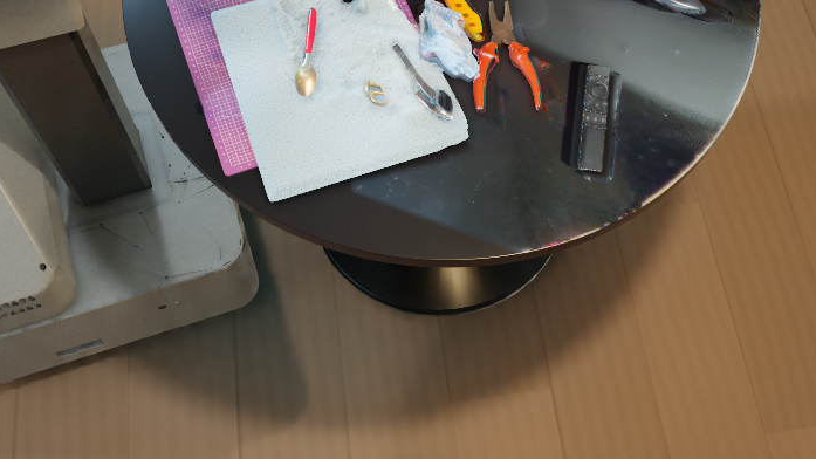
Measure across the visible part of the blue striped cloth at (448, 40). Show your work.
Real span ~ 6.4 cm
Edge pixels: (420, 48), (466, 35)
Span in the image = sqrt((466 - 420)**2 + (48 - 35)**2) = 48 px
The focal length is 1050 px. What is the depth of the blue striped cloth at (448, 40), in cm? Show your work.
Distance from the camera = focal length * real span / span in the image = 1050 * 6.4 / 48 = 140.0 cm
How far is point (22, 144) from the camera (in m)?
1.692
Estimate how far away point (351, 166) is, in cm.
131.4
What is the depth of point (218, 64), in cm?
137.8
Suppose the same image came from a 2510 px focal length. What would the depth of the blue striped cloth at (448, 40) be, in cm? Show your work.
Distance from the camera = focal length * real span / span in the image = 2510 * 6.4 / 48 = 334.7 cm
